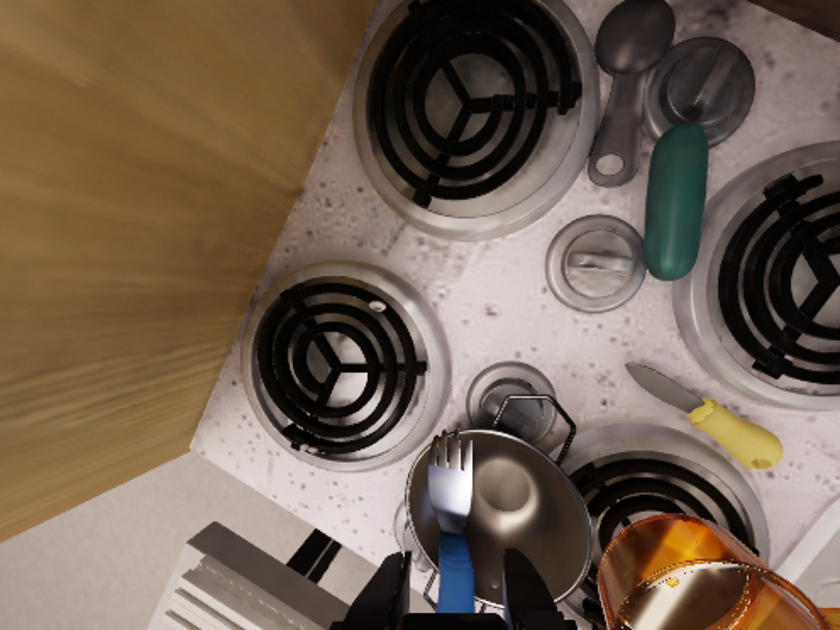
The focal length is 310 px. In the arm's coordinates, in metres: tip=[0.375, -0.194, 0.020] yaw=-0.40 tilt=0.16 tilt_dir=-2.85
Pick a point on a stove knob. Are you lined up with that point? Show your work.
Stove knob: pixel (598, 254)
Where the gripper would land: (460, 549)
Error right in the image ≈ 0.066 m
Error up in the image ≈ 0.146 m
Image right, in the arm's axes = (cos(yaw), sin(yaw)) = (cos(-0.40), sin(-0.40)) = (0.921, -0.389)
Image up, in the arm's axes = (-sin(yaw), cos(yaw)) = (0.389, 0.921)
Move = error right * image right + error up * image up = 0.066 * (0.921, -0.389) + 0.146 * (0.389, 0.921) = (0.118, 0.109) m
New position = tip + move = (0.375, -0.194) + (0.118, 0.109) = (0.493, -0.085) m
Length of the move = sqrt(0.118^2 + 0.109^2) = 0.161 m
Lined up (within 0.02 m)? 0.161 >= 0.02, so no
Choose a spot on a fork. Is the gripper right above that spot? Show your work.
Fork: pixel (458, 585)
Where the gripper would land: (460, 549)
Error right in the image ≈ -0.001 m
Error up in the image ≈ -0.021 m
Image right, in the arm's axes = (cos(yaw), sin(yaw)) = (cos(-0.40), sin(-0.40)) = (0.921, -0.389)
Image up, in the arm's axes = (-sin(yaw), cos(yaw)) = (0.389, 0.921)
Move = error right * image right + error up * image up = -0.001 * (0.921, -0.389) + (-0.021) * (0.389, 0.921) = (-0.009, -0.019) m
New position = tip + move = (0.375, -0.194) + (-0.009, -0.019) = (0.366, -0.213) m
Length of the move = sqrt((-0.009)^2 + (-0.019)^2) = 0.021 m
Lined up (within 0.02 m)? 0.021 >= 0.02, so no
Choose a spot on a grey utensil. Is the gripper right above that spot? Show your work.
Grey utensil: pixel (646, 31)
Where the gripper would land: (460, 549)
Error right in the image ≈ 0.086 m
Error up in the image ≈ 0.254 m
Image right, in the arm's axes = (cos(yaw), sin(yaw)) = (cos(-0.40), sin(-0.40)) = (0.921, -0.389)
Image up, in the arm's axes = (-sin(yaw), cos(yaw)) = (0.389, 0.921)
Move = error right * image right + error up * image up = 0.086 * (0.921, -0.389) + 0.254 * (0.389, 0.921) = (0.178, 0.200) m
New position = tip + move = (0.375, -0.194) + (0.178, 0.200) = (0.553, 0.006) m
Length of the move = sqrt(0.178^2 + 0.200^2) = 0.268 m
Lined up (within 0.02 m)? 0.268 >= 0.02, so no
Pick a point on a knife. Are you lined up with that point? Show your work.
Knife: pixel (734, 437)
Where the gripper would land: (460, 549)
Error right in the image ≈ 0.137 m
Error up in the image ≈ 0.054 m
Image right, in the arm's axes = (cos(yaw), sin(yaw)) = (cos(-0.40), sin(-0.40)) = (0.921, -0.389)
Image up, in the arm's axes = (-sin(yaw), cos(yaw)) = (0.389, 0.921)
Move = error right * image right + error up * image up = 0.137 * (0.921, -0.389) + 0.054 * (0.389, 0.921) = (0.147, -0.004) m
New position = tip + move = (0.375, -0.194) + (0.147, -0.004) = (0.522, -0.198) m
Length of the move = sqrt(0.147^2 + (-0.004)^2) = 0.147 m
Lined up (within 0.02 m)? 0.147 >= 0.02, so no
